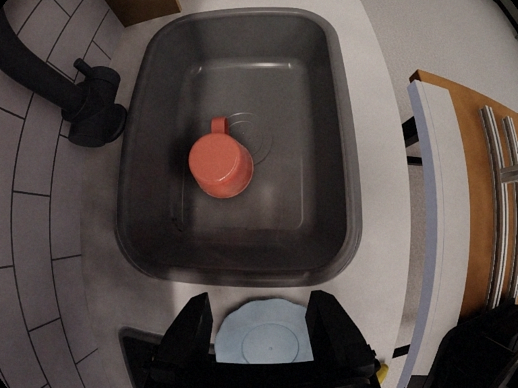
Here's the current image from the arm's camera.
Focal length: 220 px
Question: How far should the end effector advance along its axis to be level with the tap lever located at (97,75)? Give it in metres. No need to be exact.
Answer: Ignoring sideways offset, the tap lever located at (97,75) is ahead of the fingertips along the tool axis by 0.06 m.

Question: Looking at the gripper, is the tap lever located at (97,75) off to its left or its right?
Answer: With the gripper as reference, the tap lever located at (97,75) sits to the left.

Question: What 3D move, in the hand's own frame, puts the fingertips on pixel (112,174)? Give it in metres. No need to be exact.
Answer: The hand-frame displacement from the fingertips to pixel (112,174) is 0.12 m left, 0.06 m up and 0.07 m forward.

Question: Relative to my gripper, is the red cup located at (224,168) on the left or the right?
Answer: Aligning the TCP with the red cup located at (224,168) requires a shift to the left.

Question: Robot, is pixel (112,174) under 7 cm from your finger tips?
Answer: No

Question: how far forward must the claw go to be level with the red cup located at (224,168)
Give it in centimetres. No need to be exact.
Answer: The forward offset of the red cup located at (224,168) from the gripper's fingertips along the tool axis is 8 cm.

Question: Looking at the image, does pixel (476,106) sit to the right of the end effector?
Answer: Yes

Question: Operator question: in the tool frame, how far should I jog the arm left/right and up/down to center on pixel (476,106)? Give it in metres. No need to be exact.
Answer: To center pixel (476,106) on the tool axis, the gripper moves 0.33 m right and 0.15 m up.

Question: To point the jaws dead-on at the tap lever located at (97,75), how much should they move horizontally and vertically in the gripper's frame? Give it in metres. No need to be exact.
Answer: The sideways and vertical offset from the gripper's axis to the tap lever located at (97,75) is 0.12 m left and 0.14 m up.

